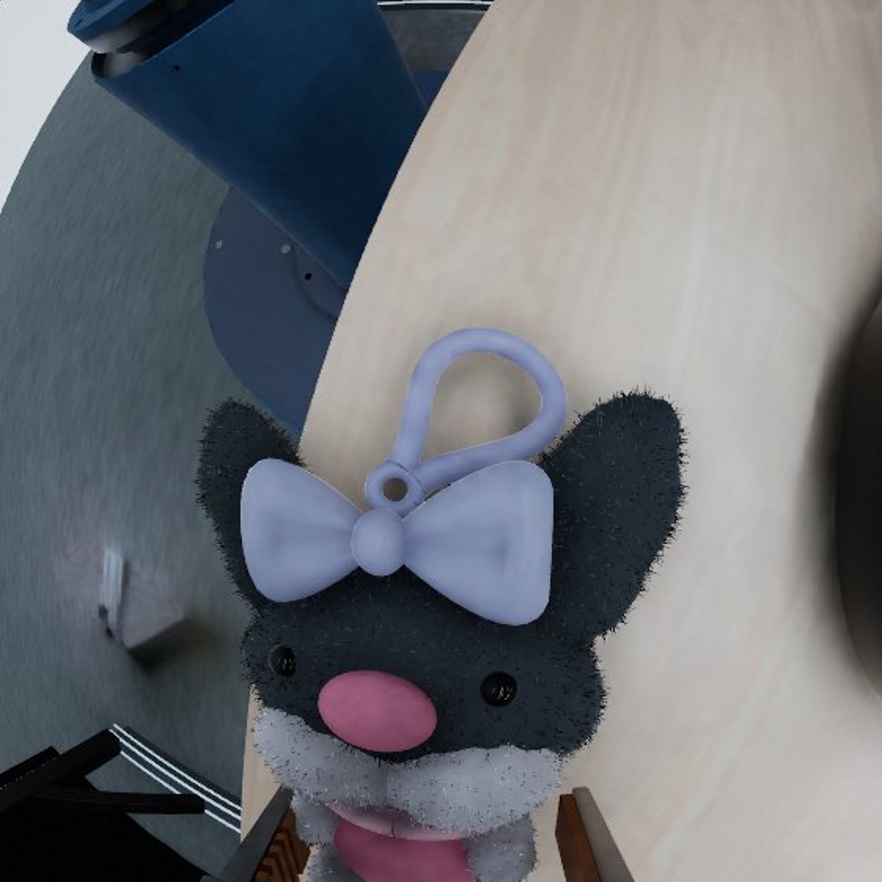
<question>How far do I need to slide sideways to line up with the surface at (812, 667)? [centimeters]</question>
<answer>Right by 10.3 cm</answer>
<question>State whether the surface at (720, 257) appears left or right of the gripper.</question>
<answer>Right</answer>
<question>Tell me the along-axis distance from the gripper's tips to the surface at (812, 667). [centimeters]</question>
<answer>0.7 cm</answer>
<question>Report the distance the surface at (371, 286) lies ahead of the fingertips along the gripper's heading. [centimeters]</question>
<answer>2.9 cm</answer>
